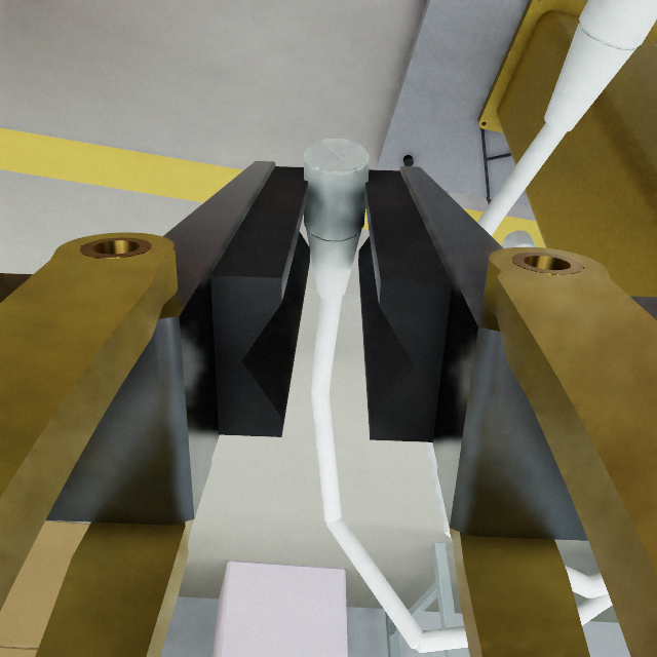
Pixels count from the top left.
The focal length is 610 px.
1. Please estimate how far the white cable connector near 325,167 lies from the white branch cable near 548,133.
0.051 m
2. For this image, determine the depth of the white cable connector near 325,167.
0.108 m
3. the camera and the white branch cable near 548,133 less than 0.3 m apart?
yes
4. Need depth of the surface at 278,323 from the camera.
0.087 m
